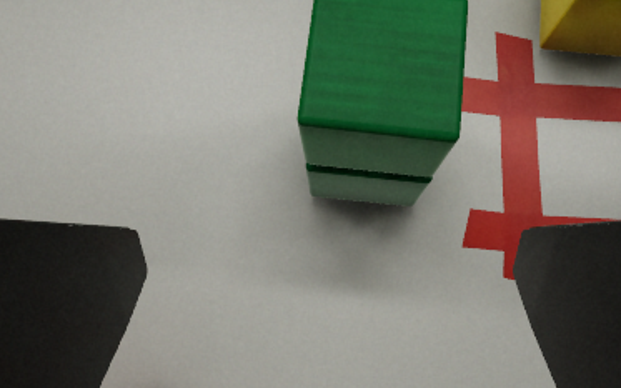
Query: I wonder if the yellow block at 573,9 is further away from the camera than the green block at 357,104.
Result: Yes.
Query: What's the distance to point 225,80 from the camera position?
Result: 28.4 cm.
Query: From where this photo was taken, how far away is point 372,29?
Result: Close to 17.8 cm.
